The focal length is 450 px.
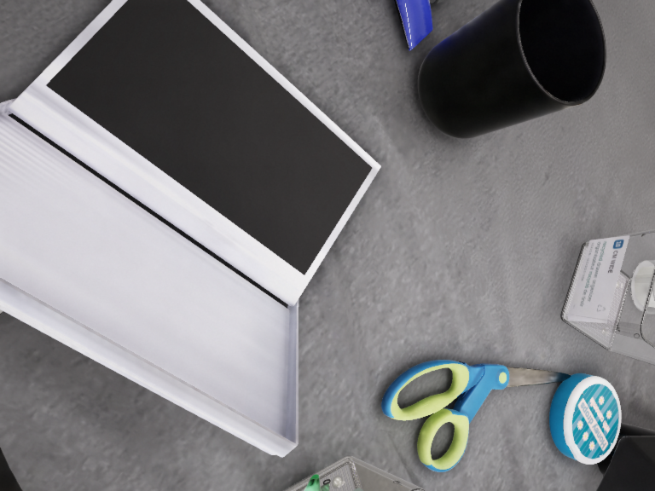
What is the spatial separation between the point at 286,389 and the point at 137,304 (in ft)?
0.282

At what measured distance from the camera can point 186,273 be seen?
9.56 inches

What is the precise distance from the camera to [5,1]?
0.785ft

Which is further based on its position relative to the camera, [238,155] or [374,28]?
[374,28]

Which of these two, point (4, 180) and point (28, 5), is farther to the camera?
point (28, 5)

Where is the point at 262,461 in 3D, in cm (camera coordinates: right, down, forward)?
(-4.3, 14.1, 29.2)

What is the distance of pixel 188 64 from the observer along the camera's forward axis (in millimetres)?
268

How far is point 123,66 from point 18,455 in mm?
217

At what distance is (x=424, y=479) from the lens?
34.6cm

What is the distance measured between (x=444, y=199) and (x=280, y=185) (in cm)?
14.7

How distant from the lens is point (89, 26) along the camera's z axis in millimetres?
246

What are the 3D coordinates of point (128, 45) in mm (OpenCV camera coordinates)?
(-113, -113, 254)

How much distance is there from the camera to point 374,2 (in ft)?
1.125

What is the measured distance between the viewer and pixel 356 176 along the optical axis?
317 millimetres

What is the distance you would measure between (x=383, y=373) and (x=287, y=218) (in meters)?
0.139

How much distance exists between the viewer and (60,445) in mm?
243

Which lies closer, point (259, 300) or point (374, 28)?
point (259, 300)
